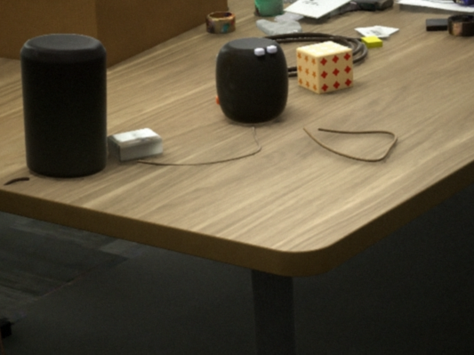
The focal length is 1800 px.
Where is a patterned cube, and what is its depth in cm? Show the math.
Position in the image: (314, 61)
Edge pixels: (297, 69), (352, 65)
Size in pixels = sqrt((352 - 297)**2 + (69 - 65)**2) = 55 px
Real size ~ 7.9 cm
Depth = focal length * real size / size in pixels = 1800 * 7.9 / 55 = 258.5 cm
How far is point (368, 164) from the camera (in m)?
2.18
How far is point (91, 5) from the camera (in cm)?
260.1
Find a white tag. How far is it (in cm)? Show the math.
Position in the image: (381, 33)
Edge pixels: (358, 31), (397, 31)
Size in pixels = 397 - 358 = 39 px
Real size ~ 5.9 cm
Depth = focal length * real size / size in pixels = 1800 * 5.9 / 39 = 272.3 cm
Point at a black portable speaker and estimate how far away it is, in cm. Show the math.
Position in the image: (246, 71)
Edge pixels: (252, 37), (252, 124)
Size in pixels = 124 - 37 = 87 px
Real size ~ 11.5 cm
Depth = focal length * real size / size in pixels = 1800 * 11.5 / 87 = 237.9 cm
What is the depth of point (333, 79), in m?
2.46
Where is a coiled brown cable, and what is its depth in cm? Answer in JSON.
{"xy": [329, 37], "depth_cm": 270.9}
